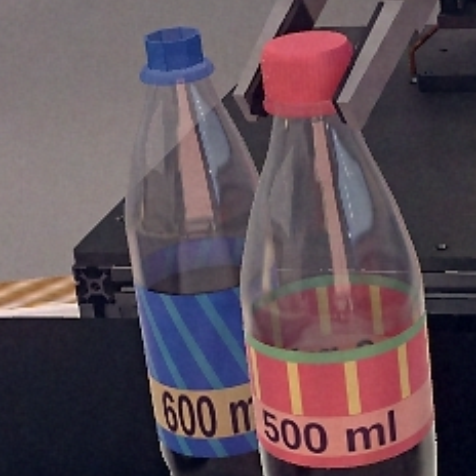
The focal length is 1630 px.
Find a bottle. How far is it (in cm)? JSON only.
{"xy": [370, 411], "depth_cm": 54.9}
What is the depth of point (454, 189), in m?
1.130
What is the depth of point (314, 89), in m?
0.524
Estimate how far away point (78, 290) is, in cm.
110.3
